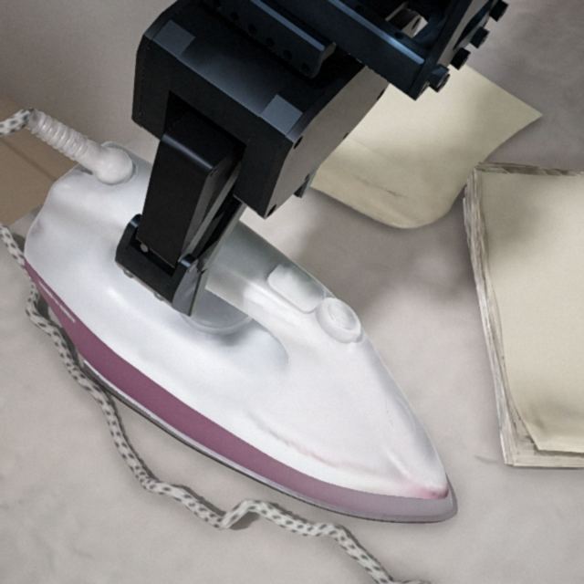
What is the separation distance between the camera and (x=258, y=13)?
0.680ft

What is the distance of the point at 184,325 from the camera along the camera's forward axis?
36.9 cm

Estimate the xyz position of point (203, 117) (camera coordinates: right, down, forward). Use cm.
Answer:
(-2.6, -5.3, 23.3)

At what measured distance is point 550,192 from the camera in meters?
0.464

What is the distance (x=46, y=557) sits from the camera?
361 mm

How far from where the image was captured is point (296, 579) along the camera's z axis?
36.5 centimetres

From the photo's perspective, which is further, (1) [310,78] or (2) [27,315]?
(2) [27,315]

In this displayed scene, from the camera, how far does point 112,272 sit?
37.3 cm

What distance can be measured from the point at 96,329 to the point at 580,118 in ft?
1.265

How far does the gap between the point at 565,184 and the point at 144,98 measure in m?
0.314

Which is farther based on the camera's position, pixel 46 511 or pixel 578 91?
pixel 578 91

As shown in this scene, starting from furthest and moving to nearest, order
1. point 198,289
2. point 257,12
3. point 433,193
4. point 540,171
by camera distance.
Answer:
point 433,193, point 540,171, point 198,289, point 257,12

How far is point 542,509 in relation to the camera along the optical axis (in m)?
0.394

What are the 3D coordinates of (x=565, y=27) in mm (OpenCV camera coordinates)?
(220, -213, 624)

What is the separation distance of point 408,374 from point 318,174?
15.1 centimetres

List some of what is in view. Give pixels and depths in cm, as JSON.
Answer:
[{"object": "white cord", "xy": [210, 516], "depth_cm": 35.4}]

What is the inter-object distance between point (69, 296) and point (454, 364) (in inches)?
8.38

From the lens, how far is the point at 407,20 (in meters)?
0.242
